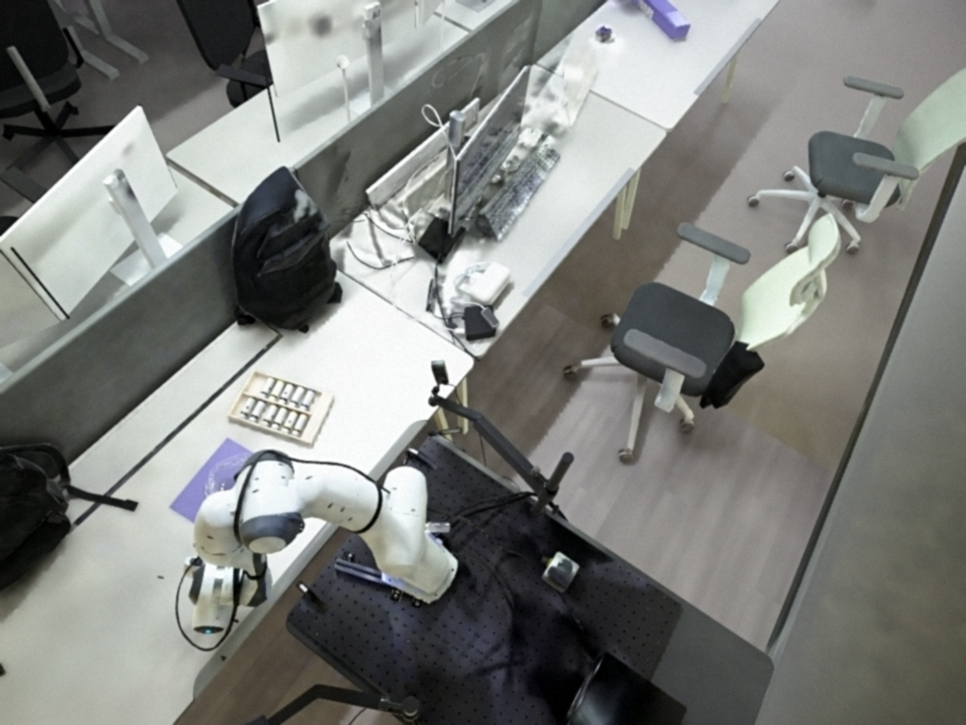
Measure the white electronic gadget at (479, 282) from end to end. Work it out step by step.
Actual span ≈ 18.5 cm
Opposite edges: (466, 300), (496, 262)
Span in the image = √((496 - 466)² + (300 - 262)²) = 48 px
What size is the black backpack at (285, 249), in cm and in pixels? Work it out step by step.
Actual span ≈ 54.8 cm
Opposite edges: (281, 166), (289, 330)
Span in the image = √((289 - 281)² + (330 - 166)²) = 164 px
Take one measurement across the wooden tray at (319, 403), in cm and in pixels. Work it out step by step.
Actual span ≈ 28.8 cm
Opposite edges: (240, 392), (322, 420)
Span in the image = √((322 - 240)² + (420 - 392)²) = 87 px
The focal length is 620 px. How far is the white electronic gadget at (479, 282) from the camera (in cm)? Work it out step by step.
Depth = focal length · actual span / span in the image = 620 · 18.5 / 48 = 239.0 cm
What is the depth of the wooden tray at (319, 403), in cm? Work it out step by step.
Depth = focal length · actual span / span in the image = 620 · 28.8 / 87 = 205.2 cm
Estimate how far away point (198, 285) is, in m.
1.936
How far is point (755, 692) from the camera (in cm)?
169.0
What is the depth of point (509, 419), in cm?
288.9
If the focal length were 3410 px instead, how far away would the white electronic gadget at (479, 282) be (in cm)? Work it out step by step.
Depth = focal length · actual span / span in the image = 3410 · 18.5 / 48 = 1314.3 cm
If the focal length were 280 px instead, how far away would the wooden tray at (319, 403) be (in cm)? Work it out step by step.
Depth = focal length · actual span / span in the image = 280 · 28.8 / 87 = 92.7 cm
